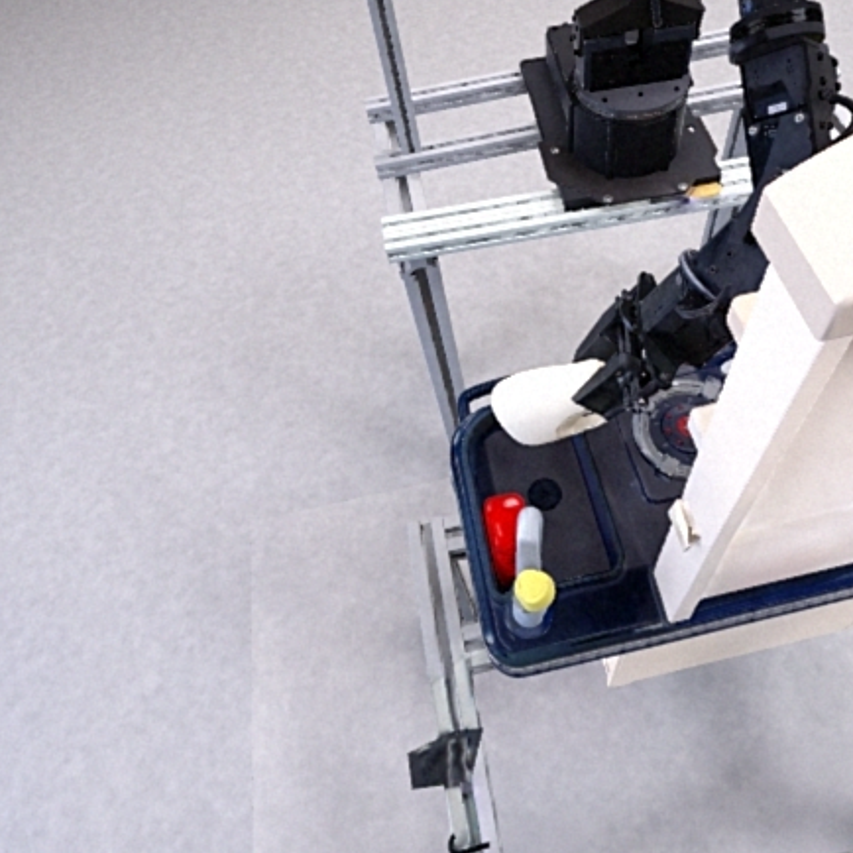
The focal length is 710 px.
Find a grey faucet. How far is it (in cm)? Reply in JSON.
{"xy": [529, 580], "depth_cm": 41.0}
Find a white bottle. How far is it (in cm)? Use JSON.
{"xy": [523, 415], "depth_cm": 46.3}
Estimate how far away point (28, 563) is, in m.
1.058
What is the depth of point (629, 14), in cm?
54.9
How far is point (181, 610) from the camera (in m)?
1.001
